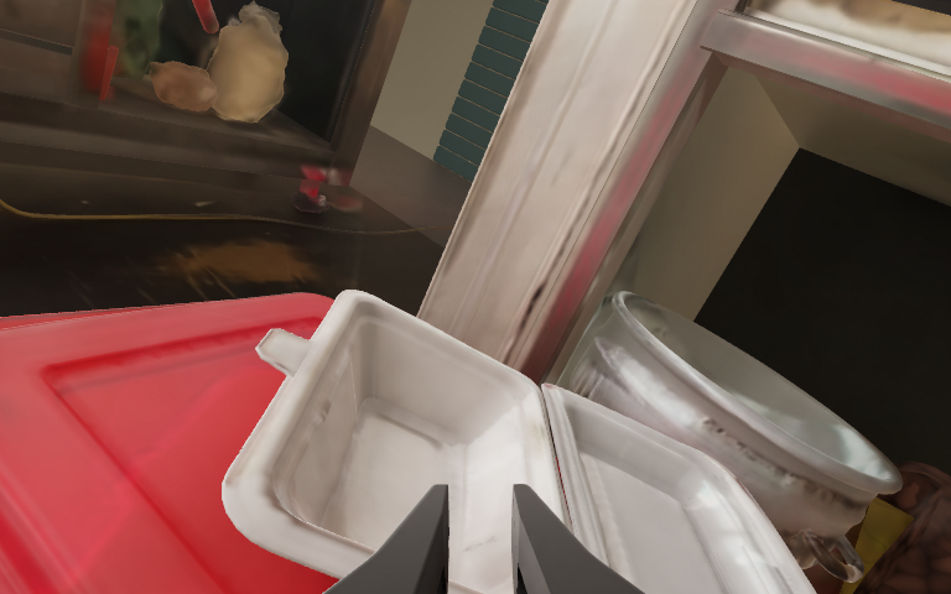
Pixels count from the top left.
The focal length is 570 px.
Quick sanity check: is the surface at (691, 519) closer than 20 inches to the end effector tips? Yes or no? yes
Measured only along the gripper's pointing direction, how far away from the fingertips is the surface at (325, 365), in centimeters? 10.9 centimeters along the approach axis.
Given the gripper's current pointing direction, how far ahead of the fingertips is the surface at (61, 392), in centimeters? I'd say 10.6 centimeters.
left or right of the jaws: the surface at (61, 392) Left for the surface at (61, 392).
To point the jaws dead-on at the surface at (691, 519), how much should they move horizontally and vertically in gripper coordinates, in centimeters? Move the gripper 11.7 centimeters to the right and 13.9 centimeters down.
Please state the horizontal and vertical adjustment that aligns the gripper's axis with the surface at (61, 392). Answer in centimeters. The in-plane displacement from the gripper axis to the surface at (61, 392) amounts to 16.2 centimeters to the left and 3.2 centimeters down.
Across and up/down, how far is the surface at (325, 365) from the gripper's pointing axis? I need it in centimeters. The alignment correction needed for the surface at (325, 365) in the gripper's frame is 5.9 centimeters to the left and 2.1 centimeters down.
